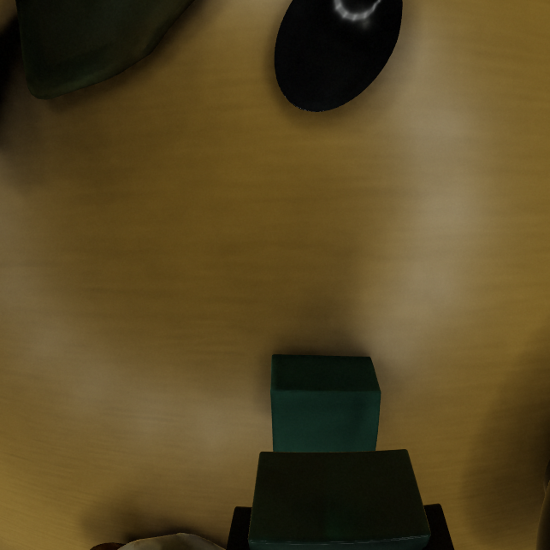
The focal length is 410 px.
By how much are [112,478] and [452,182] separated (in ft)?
0.666

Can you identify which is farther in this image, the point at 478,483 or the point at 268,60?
the point at 478,483

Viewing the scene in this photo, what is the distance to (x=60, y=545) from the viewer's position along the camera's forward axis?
0.717ft

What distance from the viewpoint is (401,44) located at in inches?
4.11

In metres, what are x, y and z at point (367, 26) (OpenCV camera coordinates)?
(0.026, -0.073, 0.101)

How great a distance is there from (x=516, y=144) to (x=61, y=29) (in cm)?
14.9

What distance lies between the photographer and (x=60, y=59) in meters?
0.100

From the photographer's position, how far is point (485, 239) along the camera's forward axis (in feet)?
0.405

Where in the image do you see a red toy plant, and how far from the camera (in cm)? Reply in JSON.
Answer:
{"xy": [68, 18], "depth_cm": 9.3}

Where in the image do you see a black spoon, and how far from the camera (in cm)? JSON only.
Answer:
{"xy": [361, 20], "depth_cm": 10.1}

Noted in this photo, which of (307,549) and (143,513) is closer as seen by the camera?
(307,549)

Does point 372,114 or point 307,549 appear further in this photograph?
point 372,114

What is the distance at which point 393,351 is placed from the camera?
5.53 inches

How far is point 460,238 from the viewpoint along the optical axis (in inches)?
4.89

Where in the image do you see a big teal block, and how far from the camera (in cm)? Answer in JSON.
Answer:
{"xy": [310, 501], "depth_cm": 7.9}

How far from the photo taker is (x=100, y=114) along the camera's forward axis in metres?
0.119

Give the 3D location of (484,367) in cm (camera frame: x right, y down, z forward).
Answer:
(8.1, 3.7, 14.1)

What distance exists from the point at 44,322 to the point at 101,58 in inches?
4.11

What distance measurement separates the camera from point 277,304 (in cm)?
13.7

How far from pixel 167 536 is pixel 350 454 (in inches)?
5.95
